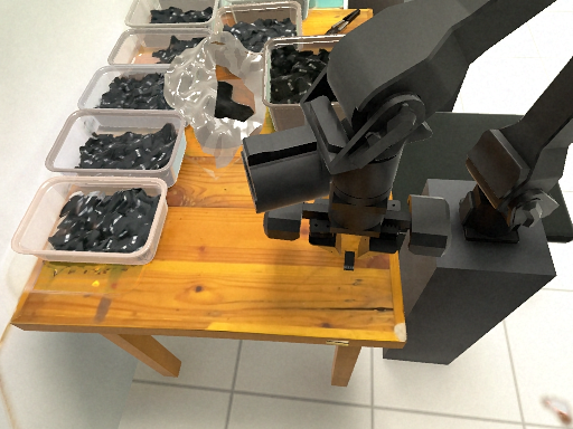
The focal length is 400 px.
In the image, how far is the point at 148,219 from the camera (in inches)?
21.24

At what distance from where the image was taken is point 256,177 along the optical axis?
295 millimetres

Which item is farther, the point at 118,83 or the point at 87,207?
the point at 118,83

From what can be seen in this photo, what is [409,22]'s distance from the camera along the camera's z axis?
24.8 cm

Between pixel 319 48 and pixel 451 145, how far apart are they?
385 mm

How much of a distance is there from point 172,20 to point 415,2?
0.693 metres

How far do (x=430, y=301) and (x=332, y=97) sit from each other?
38.6cm

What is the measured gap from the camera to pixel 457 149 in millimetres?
852

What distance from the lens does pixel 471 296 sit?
21.82 inches

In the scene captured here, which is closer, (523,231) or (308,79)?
(523,231)

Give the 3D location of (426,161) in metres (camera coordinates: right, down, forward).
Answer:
(0.297, -0.112, 0.839)

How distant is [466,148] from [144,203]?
0.670 metres

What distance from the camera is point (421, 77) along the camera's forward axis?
240mm

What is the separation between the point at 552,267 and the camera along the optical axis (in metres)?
0.483

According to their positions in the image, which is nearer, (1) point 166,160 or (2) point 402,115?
(2) point 402,115

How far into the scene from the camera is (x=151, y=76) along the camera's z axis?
0.677 metres

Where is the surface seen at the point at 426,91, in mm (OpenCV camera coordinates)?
(89, -78, 250)

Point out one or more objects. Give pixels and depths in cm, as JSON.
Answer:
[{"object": "clear tub", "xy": [234, 15], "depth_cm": 76.6}, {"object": "clear plastic bag", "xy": [186, 94], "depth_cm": 60.1}]
